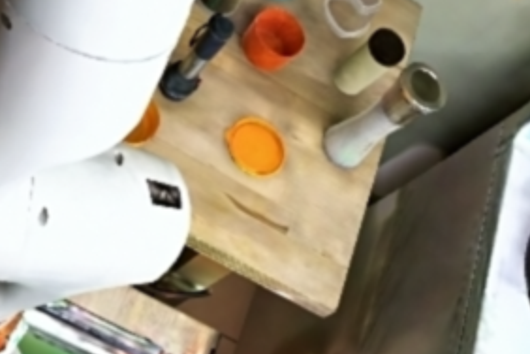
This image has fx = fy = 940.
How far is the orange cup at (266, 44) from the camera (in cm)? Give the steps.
Physical size ~ 8.5 cm
Edges: (249, 62), (294, 17)
Size in the image = sqrt((294 - 249)**2 + (62 - 17)**2) = 64 px
Distance = focal length * physical size / size in the image = 940 * 8.5 / 64 = 124.8 cm
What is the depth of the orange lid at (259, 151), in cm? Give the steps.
Physical size ~ 7.9 cm
Edges: (233, 124), (277, 169)
Size in the image = sqrt((277 - 233)**2 + (169 - 124)**2) = 63 px
Distance = focal length * physical size / size in the image = 940 * 7.9 / 63 = 117.9 cm
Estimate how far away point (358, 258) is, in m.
1.723
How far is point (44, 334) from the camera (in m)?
0.981
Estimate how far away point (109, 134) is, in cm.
54.7
